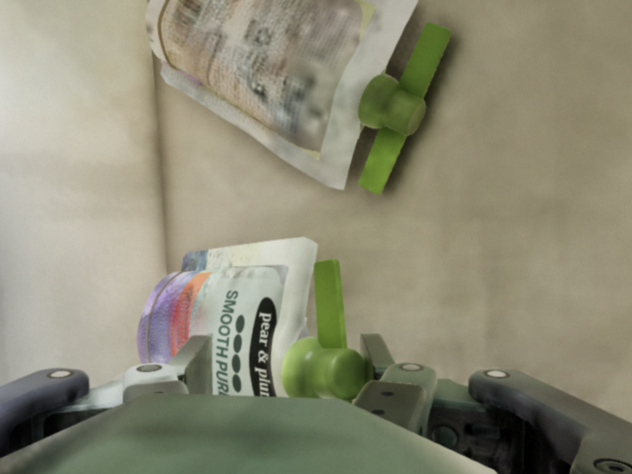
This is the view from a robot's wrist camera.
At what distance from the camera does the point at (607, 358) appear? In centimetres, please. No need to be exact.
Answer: 18 centimetres
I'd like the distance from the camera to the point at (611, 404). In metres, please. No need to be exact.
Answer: 0.18 metres
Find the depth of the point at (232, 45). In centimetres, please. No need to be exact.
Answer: 24 centimetres
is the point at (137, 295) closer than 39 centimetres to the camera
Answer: yes
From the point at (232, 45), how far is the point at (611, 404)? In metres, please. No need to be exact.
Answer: 0.19 metres
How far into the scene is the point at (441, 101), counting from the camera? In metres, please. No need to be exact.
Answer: 0.21 metres
